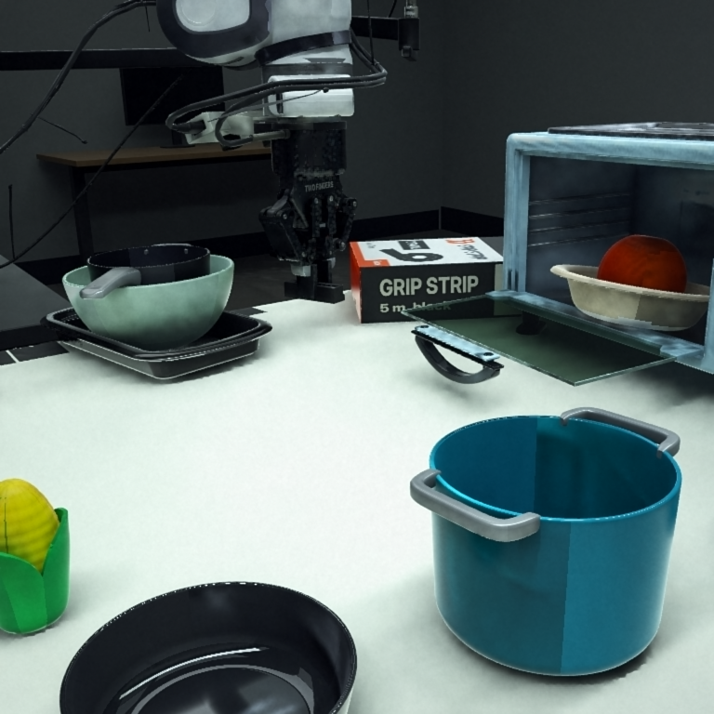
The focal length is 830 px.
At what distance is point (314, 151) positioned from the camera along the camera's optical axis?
788 millimetres

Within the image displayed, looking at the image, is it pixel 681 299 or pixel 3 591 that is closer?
pixel 3 591

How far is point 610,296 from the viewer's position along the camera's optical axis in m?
0.70

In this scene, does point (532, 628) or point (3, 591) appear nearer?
point (532, 628)

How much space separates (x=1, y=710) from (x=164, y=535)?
14.9 cm

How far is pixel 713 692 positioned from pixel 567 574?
0.09m

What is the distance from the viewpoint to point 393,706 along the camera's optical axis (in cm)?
34.8

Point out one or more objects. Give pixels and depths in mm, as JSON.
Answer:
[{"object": "teal pot", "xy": [554, 520], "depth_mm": 328}, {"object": "black baking tray", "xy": [231, 338], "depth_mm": 772}, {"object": "cream bowl", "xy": [662, 313], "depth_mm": 690}]

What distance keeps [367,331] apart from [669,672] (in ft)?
1.86

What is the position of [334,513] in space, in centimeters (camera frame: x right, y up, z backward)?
(-1.4, -9.6, -50.8)

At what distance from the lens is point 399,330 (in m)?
0.89

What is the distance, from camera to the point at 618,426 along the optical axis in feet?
1.39

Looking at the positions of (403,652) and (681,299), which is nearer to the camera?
(403,652)

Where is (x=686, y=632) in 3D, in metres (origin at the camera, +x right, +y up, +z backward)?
(0.155, -0.130, -0.389)

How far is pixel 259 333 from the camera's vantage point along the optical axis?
2.607 ft

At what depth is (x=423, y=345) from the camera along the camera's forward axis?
2.402ft

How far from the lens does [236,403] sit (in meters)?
0.69

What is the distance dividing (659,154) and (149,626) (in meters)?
0.52
